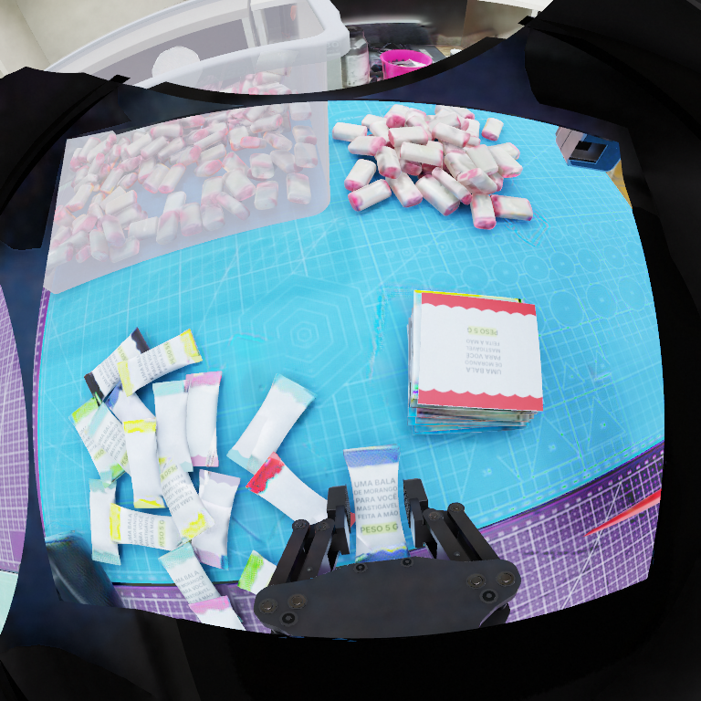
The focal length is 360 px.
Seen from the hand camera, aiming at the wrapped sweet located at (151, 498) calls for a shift down.
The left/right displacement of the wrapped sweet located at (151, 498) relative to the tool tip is 139 mm left.
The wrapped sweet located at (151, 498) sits 190 mm from the camera.
